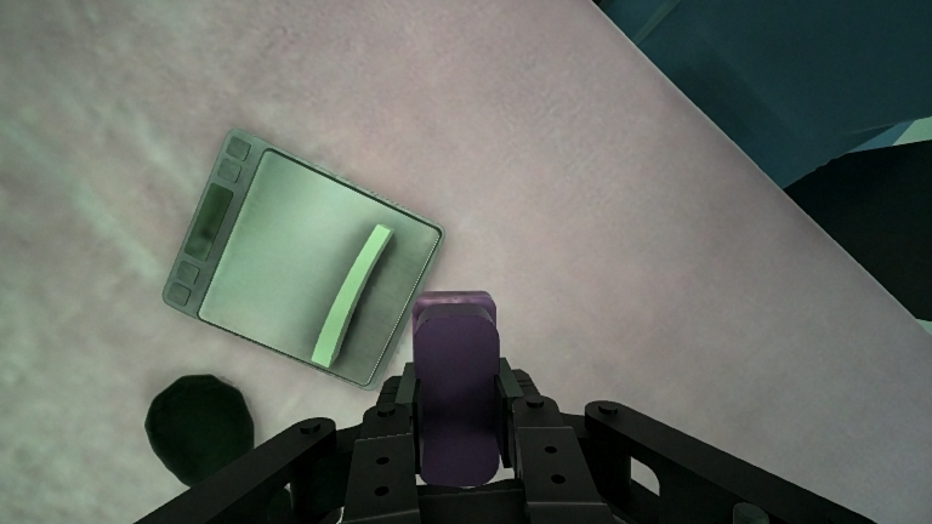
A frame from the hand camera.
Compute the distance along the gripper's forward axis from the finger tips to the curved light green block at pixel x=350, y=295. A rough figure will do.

6 cm

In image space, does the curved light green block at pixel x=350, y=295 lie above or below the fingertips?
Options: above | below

above

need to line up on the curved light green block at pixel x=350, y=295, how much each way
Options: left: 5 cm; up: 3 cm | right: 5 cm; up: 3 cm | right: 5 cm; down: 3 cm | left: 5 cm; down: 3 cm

left: 5 cm; up: 3 cm

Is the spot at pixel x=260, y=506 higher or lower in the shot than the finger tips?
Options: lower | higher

lower

